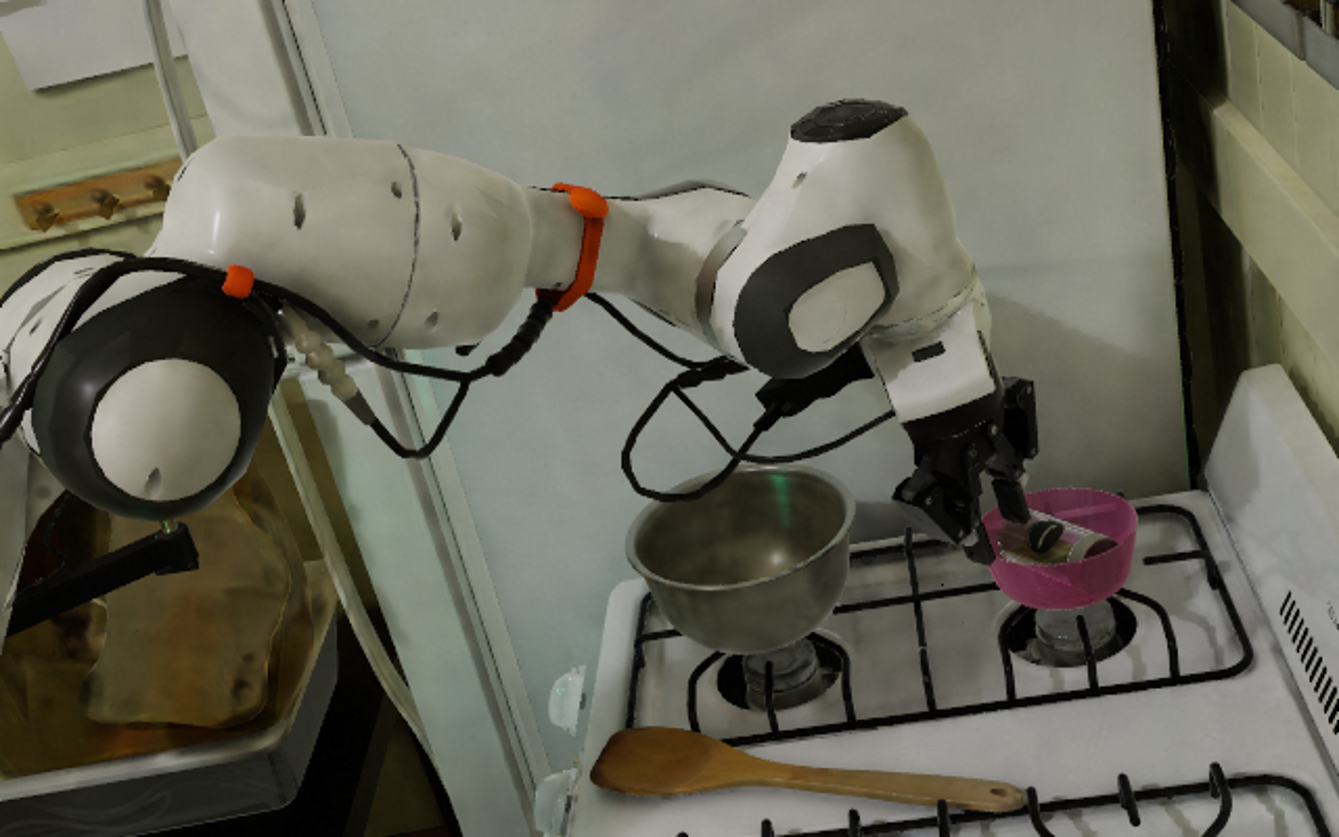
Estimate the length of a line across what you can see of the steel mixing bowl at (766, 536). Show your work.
Physical span ≈ 16.1 cm
Opposite edges: (654, 600), (855, 517)
Apparent span = sqrt((855 - 654)^2 + (600 - 517)^2) = 217 px
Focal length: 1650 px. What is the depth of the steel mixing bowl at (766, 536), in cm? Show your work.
Distance from the camera = focal length * physical span / apparent span = 1650 * 16.1 / 217 = 122.4 cm
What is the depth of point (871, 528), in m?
1.470
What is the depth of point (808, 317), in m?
0.979
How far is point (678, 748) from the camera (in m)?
1.213
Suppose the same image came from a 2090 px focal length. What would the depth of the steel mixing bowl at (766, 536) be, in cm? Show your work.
Distance from the camera = focal length * physical span / apparent span = 2090 * 16.1 / 217 = 155.1 cm
